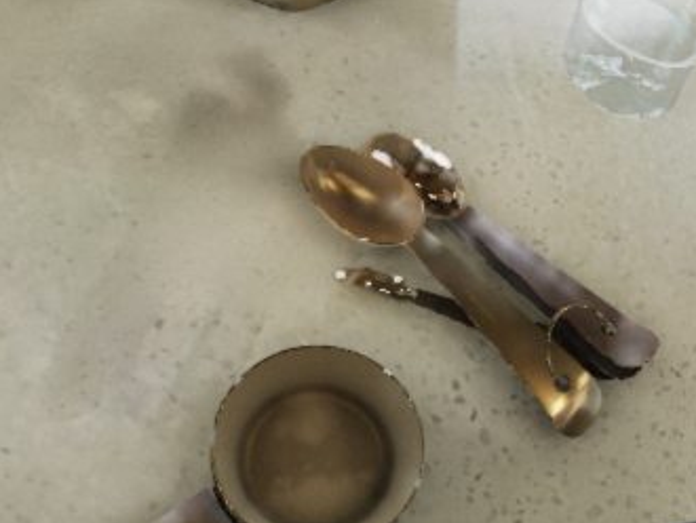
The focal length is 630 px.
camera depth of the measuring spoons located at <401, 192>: 23.0 centimetres.
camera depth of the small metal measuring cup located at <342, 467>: 18.1 centimetres.
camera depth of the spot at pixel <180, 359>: 20.2 centimetres.
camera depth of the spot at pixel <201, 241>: 22.6 centimetres.
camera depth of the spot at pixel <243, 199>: 23.8 centimetres.
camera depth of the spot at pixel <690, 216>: 24.8 centimetres.
